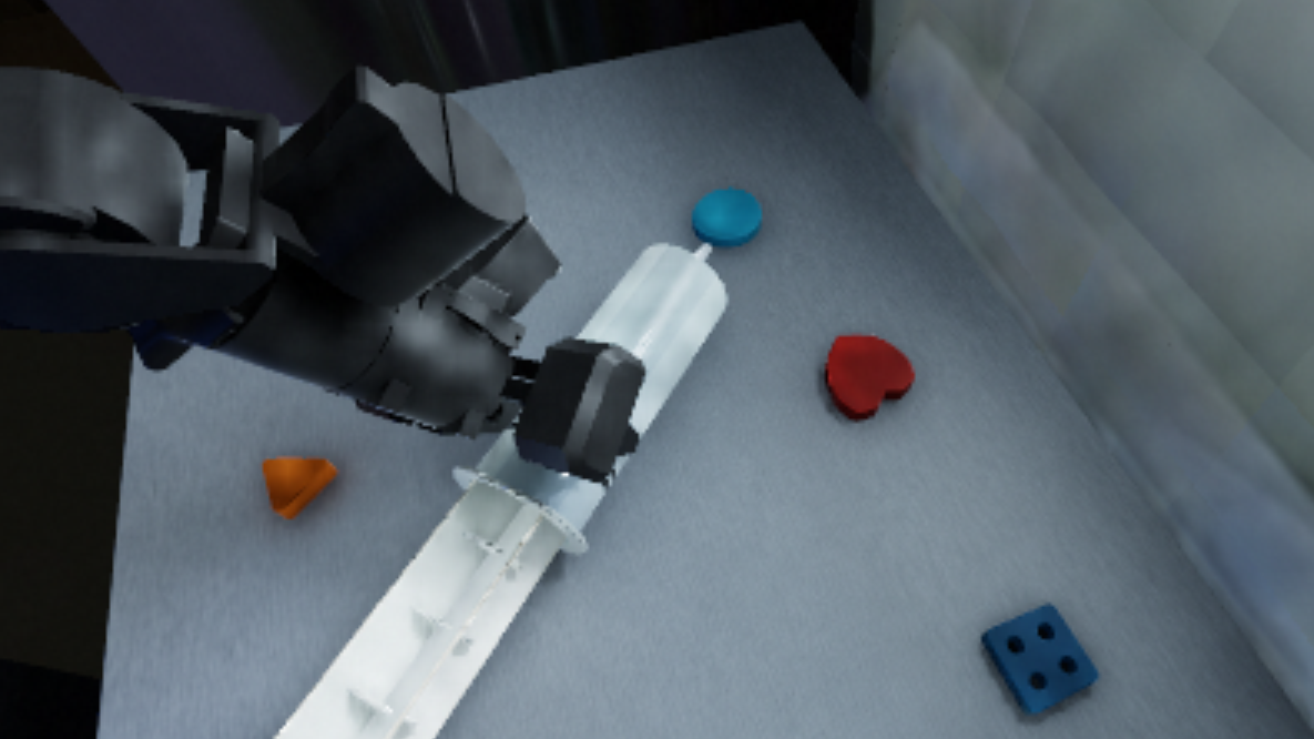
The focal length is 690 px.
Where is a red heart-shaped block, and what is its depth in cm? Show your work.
Position in the image: (886, 377)
Edge pixels: (825, 379), (913, 379)
Size in pixels = 913 - 825 = 88 px
Physical size ≈ 6.0 cm
Depth = focal length × physical size / size in pixels = 690 × 6.0 / 88 = 47.0 cm
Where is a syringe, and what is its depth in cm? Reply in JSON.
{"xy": [437, 614], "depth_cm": 35.4}
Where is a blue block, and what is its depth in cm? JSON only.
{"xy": [1069, 647], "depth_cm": 38.4}
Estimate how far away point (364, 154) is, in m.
0.225
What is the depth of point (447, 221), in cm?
23.5
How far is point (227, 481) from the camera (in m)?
0.440
